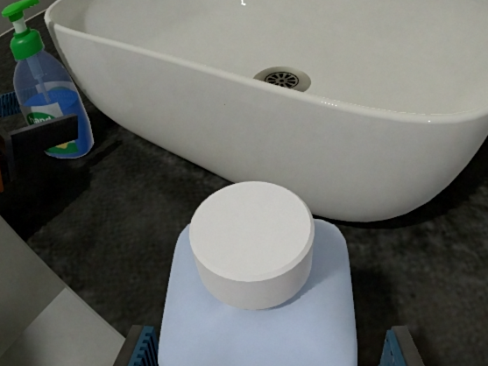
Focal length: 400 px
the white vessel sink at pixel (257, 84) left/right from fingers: Left by 0.7 centimeters.
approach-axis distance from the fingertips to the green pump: 19.2 centimeters.
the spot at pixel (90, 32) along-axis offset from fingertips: 33.5 centimeters.
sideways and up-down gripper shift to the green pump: Left by 20.6 centimeters, then up by 13.6 centimeters.
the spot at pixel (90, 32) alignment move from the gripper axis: Left by 21.2 centimeters, then up by 14.7 centimeters.
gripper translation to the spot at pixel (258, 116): Left by 0.7 centimeters, then up by 7.2 centimeters, then forward by 11.0 centimeters.
